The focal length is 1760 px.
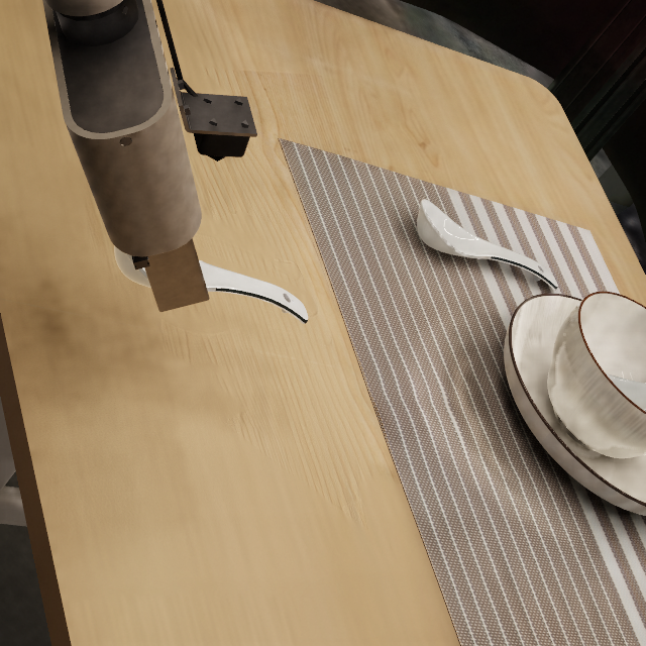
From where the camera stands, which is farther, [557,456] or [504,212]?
[504,212]

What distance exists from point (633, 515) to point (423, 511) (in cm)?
19.2

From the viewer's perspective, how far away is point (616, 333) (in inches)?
46.99

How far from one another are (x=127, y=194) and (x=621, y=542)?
484 mm

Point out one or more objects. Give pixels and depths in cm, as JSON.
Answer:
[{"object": "white soup spoon", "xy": [289, 302], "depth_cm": 98.0}]

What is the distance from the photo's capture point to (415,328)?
1.149m

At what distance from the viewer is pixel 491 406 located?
1.141m

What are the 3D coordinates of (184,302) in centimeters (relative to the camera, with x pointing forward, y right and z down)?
(91.9, -7.2, -1.1)

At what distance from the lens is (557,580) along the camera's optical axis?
106.0 centimetres

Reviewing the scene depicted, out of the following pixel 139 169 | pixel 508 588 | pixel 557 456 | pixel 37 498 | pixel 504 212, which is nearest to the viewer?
pixel 139 169

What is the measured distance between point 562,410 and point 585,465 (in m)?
0.054

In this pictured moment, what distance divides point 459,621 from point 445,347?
0.228m

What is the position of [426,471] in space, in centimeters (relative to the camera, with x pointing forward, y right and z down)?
(105.6, 6.2, 8.9)

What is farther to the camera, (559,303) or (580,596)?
(559,303)

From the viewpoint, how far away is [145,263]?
2.690 ft

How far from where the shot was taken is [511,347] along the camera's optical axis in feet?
3.723

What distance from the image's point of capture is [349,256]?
1.159 metres

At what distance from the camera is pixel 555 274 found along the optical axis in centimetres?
130.4
